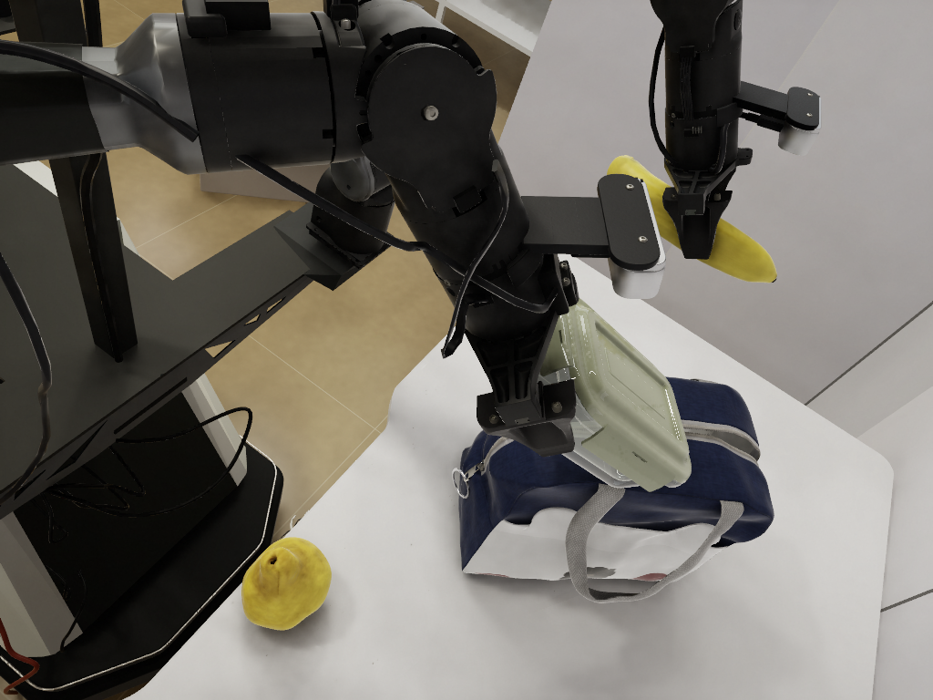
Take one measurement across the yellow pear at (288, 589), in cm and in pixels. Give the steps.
Real size: about 6.3 cm
Opposite edges: (257, 558), (312, 612)
Size in pixels = sqrt((312 - 257)^2 + (612 - 558)^2) = 77 px
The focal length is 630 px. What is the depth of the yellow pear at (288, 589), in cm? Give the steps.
Distance = focal length * real size / size in pixels = 630 * 6.3 / 77 = 51.5 cm
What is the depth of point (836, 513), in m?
0.797
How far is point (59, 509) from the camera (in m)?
0.886
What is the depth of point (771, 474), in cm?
80.6
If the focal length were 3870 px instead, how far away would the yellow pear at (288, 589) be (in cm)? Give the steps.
Distance = focal length * real size / size in pixels = 3870 * 6.3 / 77 = 316.6 cm
